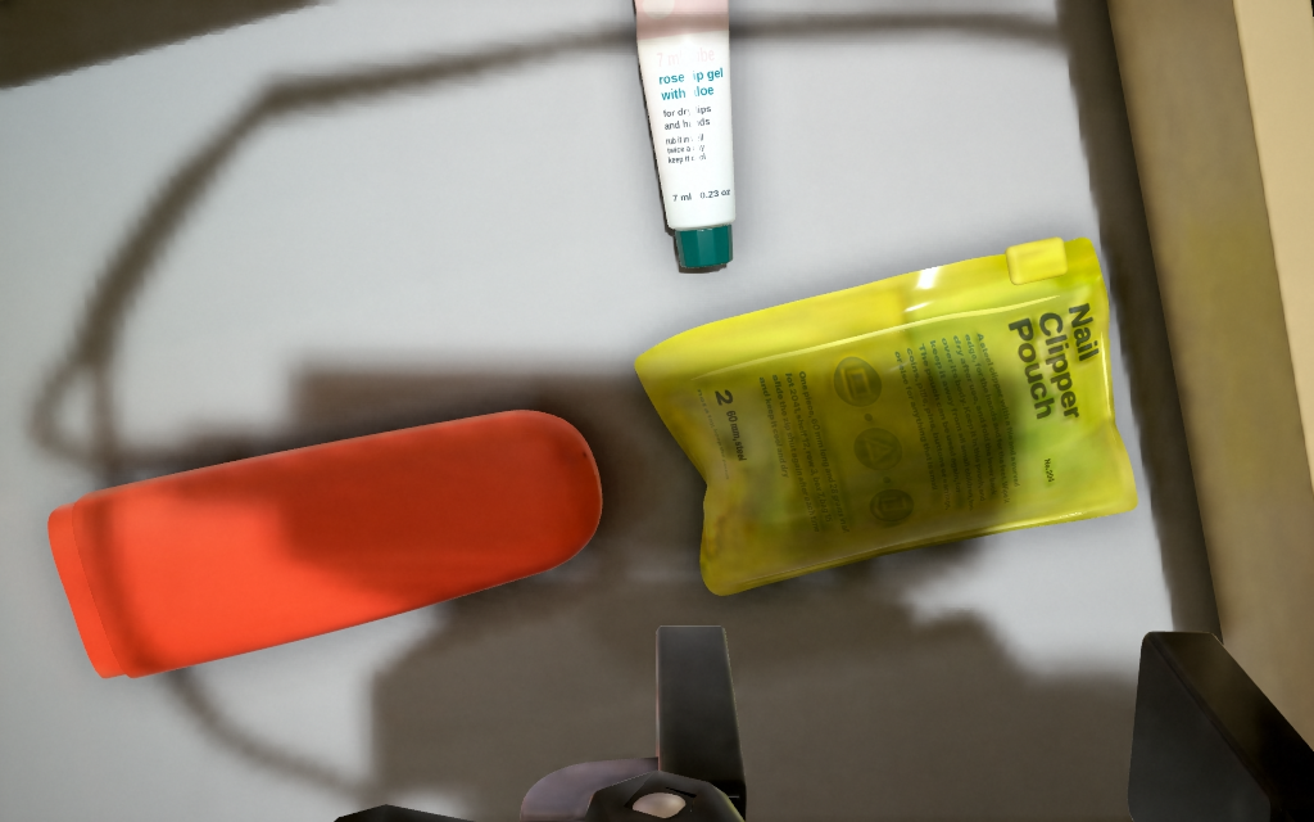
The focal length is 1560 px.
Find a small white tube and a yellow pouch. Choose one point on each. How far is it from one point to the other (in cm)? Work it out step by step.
Small white tube: pixel (674, 45), depth ~ 31.7 cm
Yellow pouch: pixel (1002, 352), depth ~ 32.4 cm
Offset in the image plane ~ 9.2 cm
Depth offset = 32.4 - 31.7 = 0.7 cm
Total distance = sqrt(offset in the image plane**2 + depth offset**2) = sqrt(9.2**2 + 0.7**2) = 9.2 cm
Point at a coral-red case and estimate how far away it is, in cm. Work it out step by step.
Pixel: (166, 567)
Opposite edges: (66, 595), (599, 475)
Size in the image = sqrt((599 - 66)**2 + (595 - 475)**2) = 546 px
Physical size ~ 12.0 cm
Distance = focal length * physical size / size in the image = 1560 * 12.0 / 546 = 34.3 cm
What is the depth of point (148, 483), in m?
0.341
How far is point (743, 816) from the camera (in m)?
0.130
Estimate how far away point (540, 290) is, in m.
0.340
